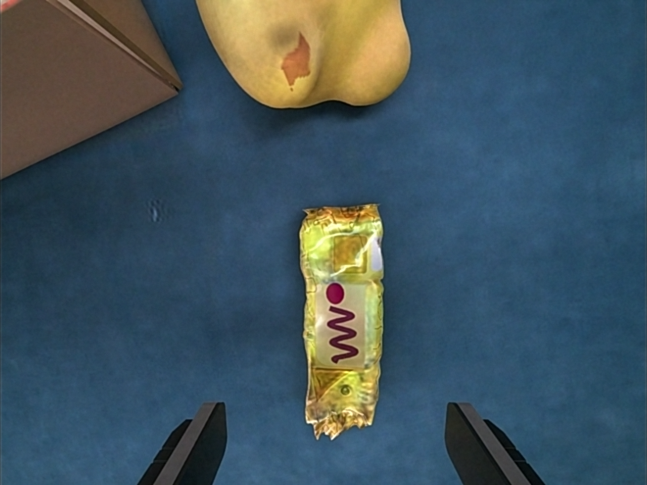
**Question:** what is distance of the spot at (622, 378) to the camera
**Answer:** 0.233 meters.

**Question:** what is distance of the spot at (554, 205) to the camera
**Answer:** 0.213 meters.

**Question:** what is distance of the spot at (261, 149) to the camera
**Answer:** 0.213 meters.

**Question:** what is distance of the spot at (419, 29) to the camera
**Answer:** 0.197 meters.

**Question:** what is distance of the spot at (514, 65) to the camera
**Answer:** 0.198 meters.

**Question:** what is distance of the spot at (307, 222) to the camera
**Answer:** 0.177 meters.

